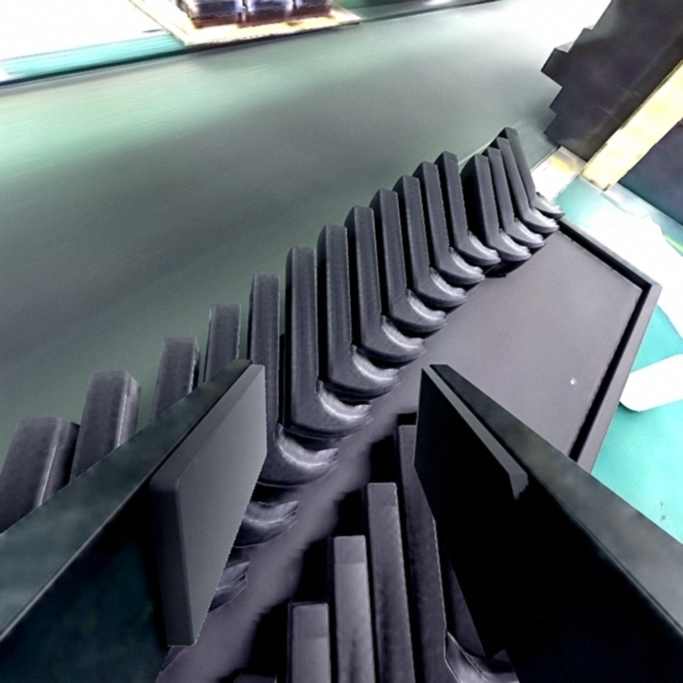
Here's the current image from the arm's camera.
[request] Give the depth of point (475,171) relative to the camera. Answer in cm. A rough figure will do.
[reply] around 25 cm
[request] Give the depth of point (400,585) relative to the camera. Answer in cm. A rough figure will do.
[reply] around 11 cm
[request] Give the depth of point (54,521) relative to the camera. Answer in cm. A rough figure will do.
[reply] around 3 cm
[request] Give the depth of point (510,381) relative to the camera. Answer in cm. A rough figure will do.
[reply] around 20 cm
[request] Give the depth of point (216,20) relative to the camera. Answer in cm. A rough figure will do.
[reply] around 51 cm
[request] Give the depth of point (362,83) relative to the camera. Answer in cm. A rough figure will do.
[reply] around 57 cm
